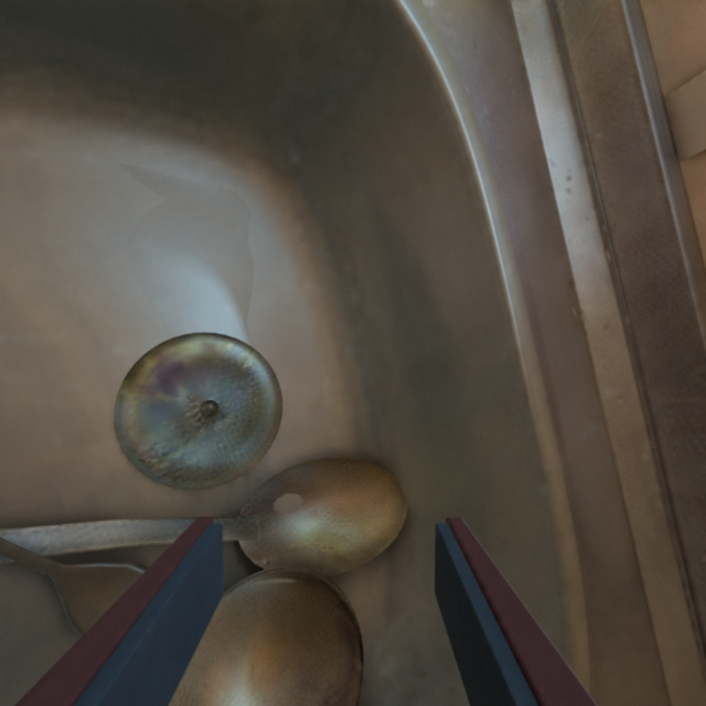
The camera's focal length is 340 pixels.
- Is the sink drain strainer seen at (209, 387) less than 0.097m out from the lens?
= No
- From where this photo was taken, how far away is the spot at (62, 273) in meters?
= 0.162
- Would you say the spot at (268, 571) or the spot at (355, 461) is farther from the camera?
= spot at (355, 461)
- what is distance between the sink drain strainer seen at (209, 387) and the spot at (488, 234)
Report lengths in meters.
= 0.164
